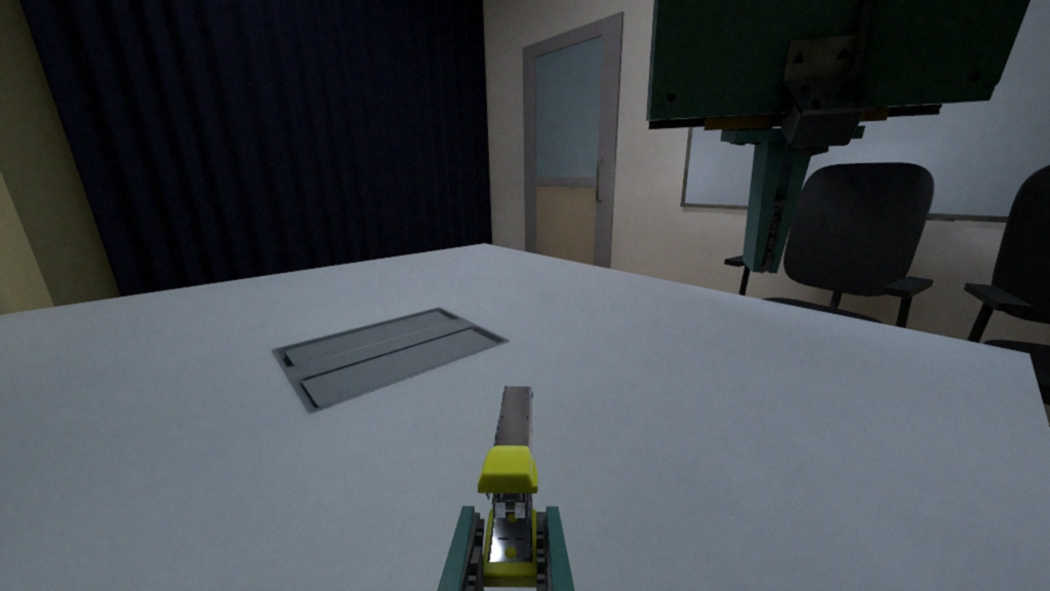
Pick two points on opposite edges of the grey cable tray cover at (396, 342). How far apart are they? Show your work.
Physical size ≈ 39.3 cm
Endpoints: (289, 382), (464, 318)
Apparent size = √((464 − 289)² + (382 − 318)²) = 186 px
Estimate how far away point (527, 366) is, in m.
0.72
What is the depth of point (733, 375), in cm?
68.1
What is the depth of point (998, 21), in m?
0.17
